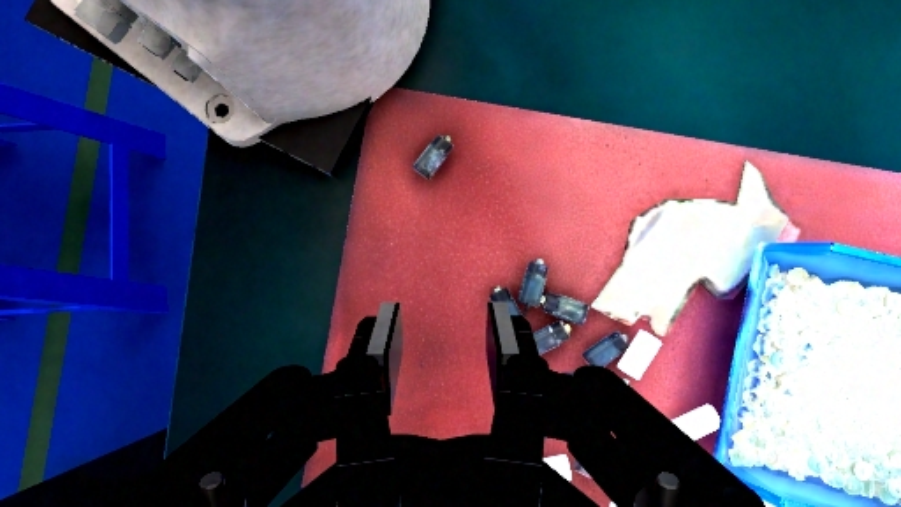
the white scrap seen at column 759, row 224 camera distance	0.326 m.
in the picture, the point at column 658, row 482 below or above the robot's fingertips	Below.
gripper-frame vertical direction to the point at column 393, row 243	Down.
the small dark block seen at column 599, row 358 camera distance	0.316 m.
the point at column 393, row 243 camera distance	0.334 m.
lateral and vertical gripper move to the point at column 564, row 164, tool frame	Right: 0.068 m, then up: 0.024 m.
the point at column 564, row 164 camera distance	0.335 m.
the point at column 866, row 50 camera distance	0.337 m.
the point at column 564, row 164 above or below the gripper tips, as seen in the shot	Above.
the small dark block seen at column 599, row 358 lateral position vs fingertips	Right: 0.083 m.
